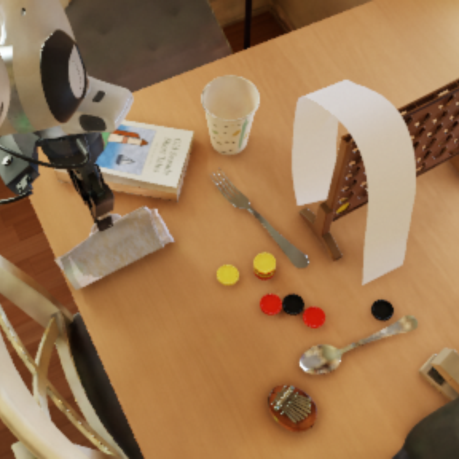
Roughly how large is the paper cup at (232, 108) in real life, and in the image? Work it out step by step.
True size ≈ 12.0 cm
Edges: (225, 76), (242, 149)
Size in the image = √((242 - 225)² + (149 - 76)²) = 75 px
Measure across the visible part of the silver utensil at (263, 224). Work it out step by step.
True size ≈ 21.4 cm
Edges: (212, 172), (305, 267)
Size in the image = √((305 - 212)² + (267 - 172)²) = 133 px
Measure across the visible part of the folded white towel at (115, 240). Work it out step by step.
True size ≈ 16.0 cm
Edges: (60, 269), (160, 218)
Size in the image = √((160 - 60)² + (269 - 218)²) = 112 px
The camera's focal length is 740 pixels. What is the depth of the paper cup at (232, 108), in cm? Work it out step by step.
Depth = focal length · true size / size in the image = 740 · 12.0 / 75 = 118.4 cm
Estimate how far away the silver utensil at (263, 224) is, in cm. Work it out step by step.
Depth = focal length · true size / size in the image = 740 · 21.4 / 133 = 119.1 cm
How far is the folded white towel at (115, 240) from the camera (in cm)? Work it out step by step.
Depth = focal length · true size / size in the image = 740 · 16.0 / 112 = 105.7 cm
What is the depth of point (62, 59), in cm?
75.1
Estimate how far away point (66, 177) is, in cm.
117.2
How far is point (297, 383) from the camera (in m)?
1.025
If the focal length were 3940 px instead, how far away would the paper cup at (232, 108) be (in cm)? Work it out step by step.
Depth = focal length · true size / size in the image = 3940 · 12.0 / 75 = 630.4 cm
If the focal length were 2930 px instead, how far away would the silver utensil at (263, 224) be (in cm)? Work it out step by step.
Depth = focal length · true size / size in the image = 2930 · 21.4 / 133 = 471.4 cm
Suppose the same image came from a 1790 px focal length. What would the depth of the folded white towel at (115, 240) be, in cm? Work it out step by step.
Depth = focal length · true size / size in the image = 1790 · 16.0 / 112 = 255.7 cm
